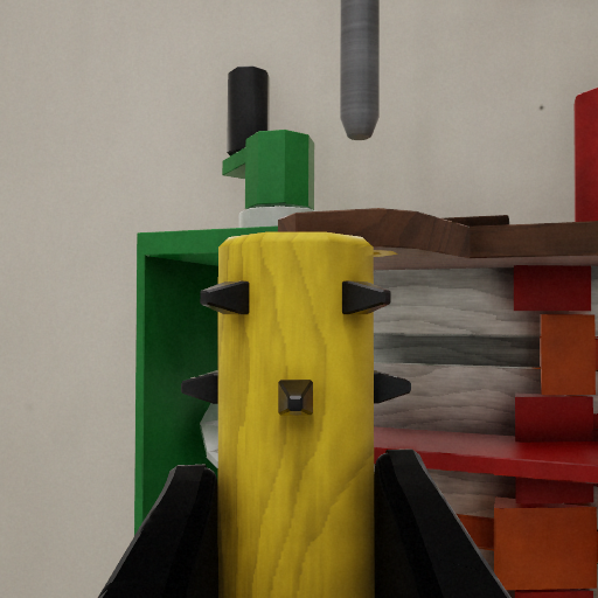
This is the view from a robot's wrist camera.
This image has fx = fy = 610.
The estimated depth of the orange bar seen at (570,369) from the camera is 15.3 centimeters.
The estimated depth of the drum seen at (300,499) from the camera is 8.0 centimeters.
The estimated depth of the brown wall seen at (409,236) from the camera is 11.3 centimeters.
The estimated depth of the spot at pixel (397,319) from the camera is 17.1 centimeters.
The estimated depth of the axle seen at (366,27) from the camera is 12.2 centimeters.
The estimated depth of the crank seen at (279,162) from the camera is 19.9 centimeters.
